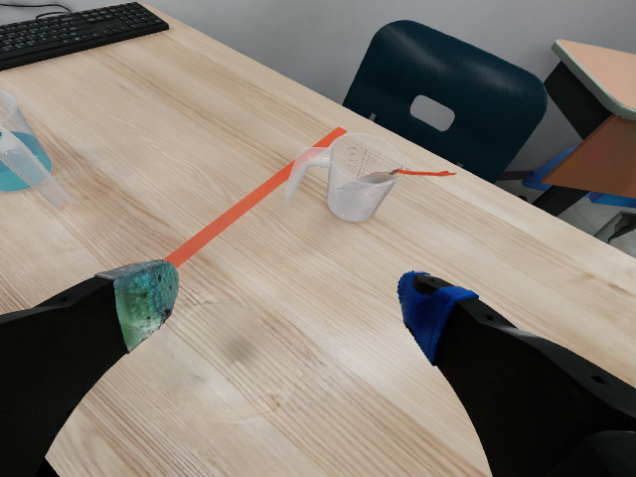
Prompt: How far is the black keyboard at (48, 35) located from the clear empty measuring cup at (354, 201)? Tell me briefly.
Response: Somewhere around 66.9 cm.

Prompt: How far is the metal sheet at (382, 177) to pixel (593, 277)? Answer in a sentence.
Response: I get 35.4 cm.

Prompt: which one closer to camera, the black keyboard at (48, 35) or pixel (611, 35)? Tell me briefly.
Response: The black keyboard at (48, 35), it seems.

